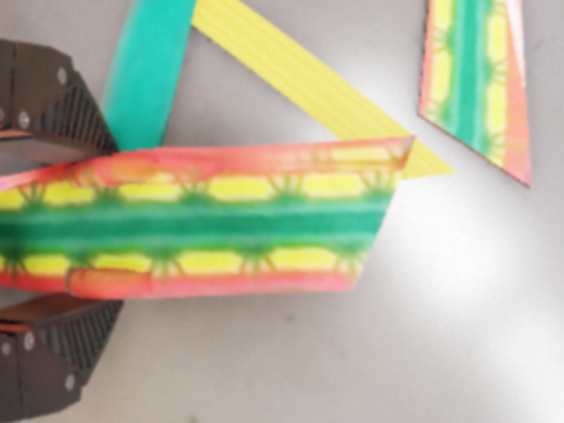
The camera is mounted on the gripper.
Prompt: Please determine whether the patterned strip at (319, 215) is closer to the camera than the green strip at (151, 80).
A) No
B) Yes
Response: B

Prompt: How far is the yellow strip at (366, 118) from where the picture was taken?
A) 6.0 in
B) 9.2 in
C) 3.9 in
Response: B

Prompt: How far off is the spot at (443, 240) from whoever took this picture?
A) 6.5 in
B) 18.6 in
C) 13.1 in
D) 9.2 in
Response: D

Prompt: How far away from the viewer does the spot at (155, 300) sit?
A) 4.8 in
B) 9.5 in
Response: B

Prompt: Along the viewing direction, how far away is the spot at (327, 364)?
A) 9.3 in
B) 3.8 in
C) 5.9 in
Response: A

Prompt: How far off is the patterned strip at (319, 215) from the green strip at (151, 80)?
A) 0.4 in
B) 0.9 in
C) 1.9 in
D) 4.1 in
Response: D

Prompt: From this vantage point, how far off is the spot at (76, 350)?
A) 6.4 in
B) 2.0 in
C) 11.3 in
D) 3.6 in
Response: A

